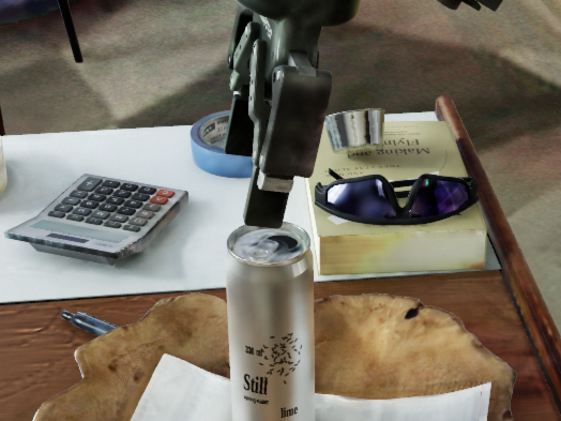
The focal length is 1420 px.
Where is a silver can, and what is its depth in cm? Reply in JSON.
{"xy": [279, 316], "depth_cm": 88.0}
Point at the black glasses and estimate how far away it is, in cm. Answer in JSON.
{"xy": [429, 191], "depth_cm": 115.6}
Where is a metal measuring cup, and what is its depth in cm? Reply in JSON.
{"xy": [340, 129], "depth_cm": 122.9}
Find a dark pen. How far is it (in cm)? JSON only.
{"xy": [76, 320], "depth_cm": 109.4}
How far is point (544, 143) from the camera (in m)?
2.213
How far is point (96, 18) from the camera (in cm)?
265.9
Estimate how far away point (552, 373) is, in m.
1.032
